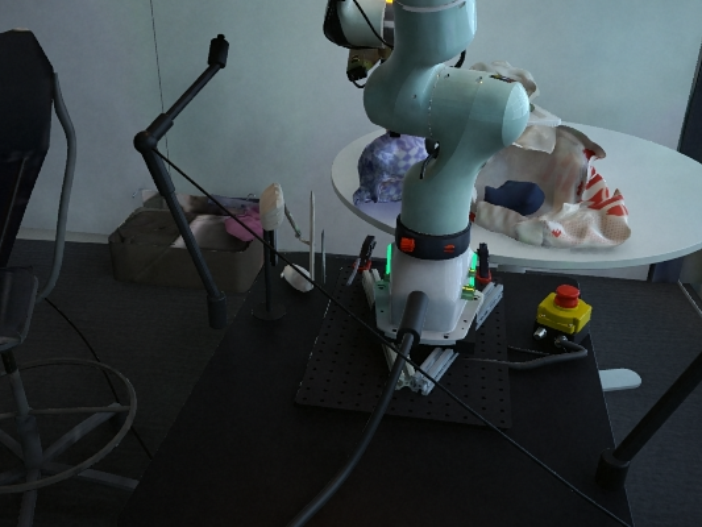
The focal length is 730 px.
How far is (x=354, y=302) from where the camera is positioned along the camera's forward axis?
1315 mm

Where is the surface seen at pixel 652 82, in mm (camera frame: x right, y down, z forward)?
(1056, -635, 2598)

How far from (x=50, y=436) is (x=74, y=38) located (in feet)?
5.215

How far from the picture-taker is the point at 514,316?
1.305 meters

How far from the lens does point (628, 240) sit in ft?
5.196

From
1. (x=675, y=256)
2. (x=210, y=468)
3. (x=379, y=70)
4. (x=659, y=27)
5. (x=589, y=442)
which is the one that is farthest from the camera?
(x=659, y=27)

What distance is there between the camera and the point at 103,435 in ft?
6.832

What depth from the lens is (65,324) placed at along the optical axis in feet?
8.486

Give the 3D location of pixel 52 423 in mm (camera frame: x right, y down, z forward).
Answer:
(-875, 468, 2122)

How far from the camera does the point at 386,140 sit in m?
1.566

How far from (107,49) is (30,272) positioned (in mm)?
1500

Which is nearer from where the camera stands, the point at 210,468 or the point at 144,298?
the point at 210,468

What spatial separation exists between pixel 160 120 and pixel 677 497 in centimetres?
162.7

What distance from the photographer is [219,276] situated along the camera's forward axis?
2.780 metres

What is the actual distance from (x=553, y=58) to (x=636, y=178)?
34.07 inches

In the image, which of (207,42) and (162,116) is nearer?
(162,116)

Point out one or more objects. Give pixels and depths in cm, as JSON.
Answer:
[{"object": "stop switch", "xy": [560, 322], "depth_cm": 119.9}]

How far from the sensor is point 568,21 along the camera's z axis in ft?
8.355
